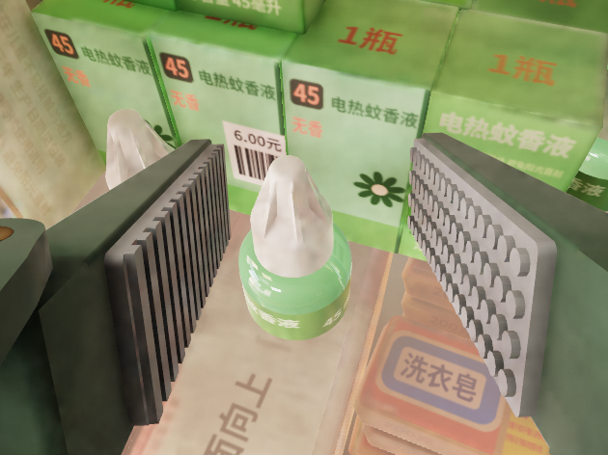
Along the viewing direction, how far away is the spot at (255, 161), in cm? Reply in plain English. The distance between the lens and the spot at (255, 161) is 20.6cm.
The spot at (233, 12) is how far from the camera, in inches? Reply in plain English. Along the camera's viewing axis, the spot at (233, 12) is 6.9in out.
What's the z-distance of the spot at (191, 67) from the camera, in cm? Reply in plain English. Relative to the camera, the spot at (191, 67) sits at a depth of 17.9cm.
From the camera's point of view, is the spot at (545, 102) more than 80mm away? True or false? True
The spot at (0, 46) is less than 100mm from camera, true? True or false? False
